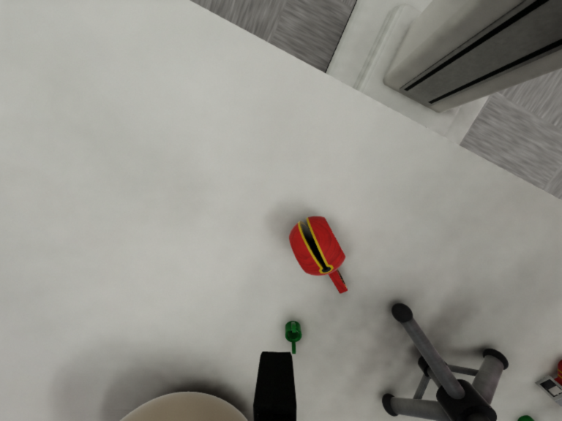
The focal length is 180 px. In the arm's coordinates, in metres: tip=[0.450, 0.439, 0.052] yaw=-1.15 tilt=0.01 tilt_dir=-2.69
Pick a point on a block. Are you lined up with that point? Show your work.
Block: pixel (312, 251)
Spot straight below the gripper: (279, 252)
Offset right in the image ≈ 0.025 m
Offset up in the image ≈ 0.023 m
Image right, in the arm's axes = (cos(yaw), sin(yaw)) = (cos(-1.15), sin(-1.15)) = (0.408, -0.913)
Image up, in the arm's axes = (-sin(yaw), cos(yaw)) = (0.913, 0.408)
Move = offset right × image right + offset up × image up = 0.025 × (0.408, -0.913) + 0.023 × (0.913, 0.408) = (0.031, -0.013) m
New position = tip + move = (0.450, 0.439) + (0.031, -0.013) = (0.481, 0.426) m
Distance to move = √(0.031² + (-0.013)²) = 0.034 m
Lined up (within 0.02 m)? 0.034 ≥ 0.02, so no
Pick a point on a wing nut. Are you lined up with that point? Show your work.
Wing nut: pixel (290, 338)
Spot straight below the gripper: (279, 252)
Offset right in the image ≈ 0.013 m
Offset up in the image ≈ -0.097 m
Image right, in the arm's axes = (cos(yaw), sin(yaw)) = (cos(-1.15), sin(-1.15)) = (0.408, -0.913)
Image up, in the arm's axes = (-sin(yaw), cos(yaw)) = (0.913, 0.408)
Move = offset right × image right + offset up × image up = 0.013 × (0.408, -0.913) + (-0.097) × (0.913, 0.408) = (-0.083, -0.051) m
New position = tip + move = (0.450, 0.439) + (-0.083, -0.051) = (0.367, 0.388) m
Distance to move = √((-0.083)² + (-0.051)²) = 0.097 m
Lined up (within 0.02 m)? 0.097 ≥ 0.02, so no
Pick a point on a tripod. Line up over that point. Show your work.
Tripod: pixel (460, 400)
Spot straight below the gripper: (279, 252)
Offset right in the image ≈ 0.159 m
Offset up in the image ≈ -0.113 m
Image right, in the arm's axes = (cos(yaw), sin(yaw)) = (cos(-1.15), sin(-1.15)) = (0.408, -0.913)
Image up, in the arm's axes = (-sin(yaw), cos(yaw)) = (0.913, 0.408)
Move = offset right × image right + offset up × image up = 0.159 × (0.408, -0.913) + (-0.113) × (0.913, 0.408) = (-0.038, -0.191) m
New position = tip + move = (0.450, 0.439) + (-0.038, -0.191) = (0.412, 0.248) m
Distance to move = √((-0.038)² + (-0.191)²) = 0.195 m
Lined up before moving (within 0.02 m)? 0.195 ≥ 0.02, so no
